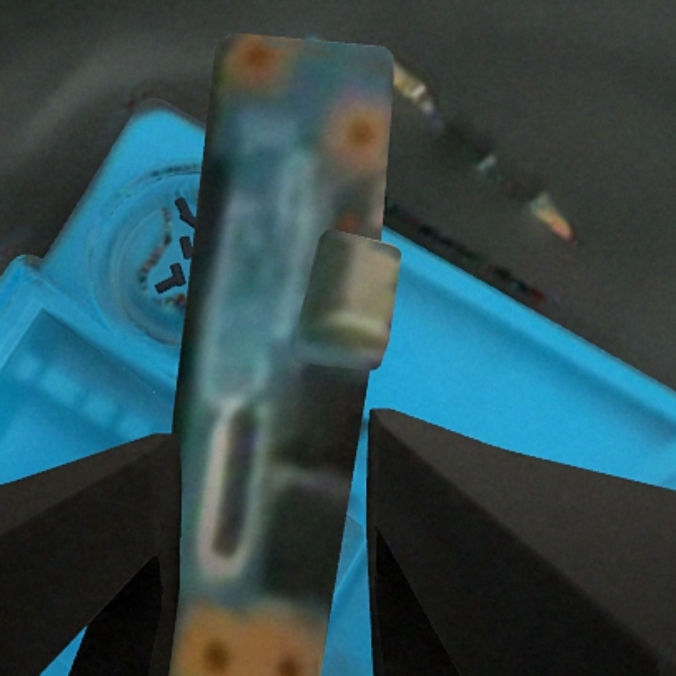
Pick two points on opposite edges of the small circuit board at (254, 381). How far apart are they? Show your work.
Actual size: about 2.1 cm
Endpoints: (178, 372), (365, 394)
Apparent size = sqrt((365 - 178)^2 + (394 - 372)^2) = 188 px
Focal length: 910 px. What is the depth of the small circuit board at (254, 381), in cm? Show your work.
Depth = focal length * actual size / apparent size = 910 * 2.1 / 188 = 10.2 cm
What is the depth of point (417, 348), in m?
0.18
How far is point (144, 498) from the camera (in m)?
0.08
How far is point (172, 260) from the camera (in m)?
0.18
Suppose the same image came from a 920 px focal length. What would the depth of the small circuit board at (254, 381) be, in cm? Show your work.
Depth = focal length * actual size / apparent size = 920 * 2.1 / 188 = 10.3 cm
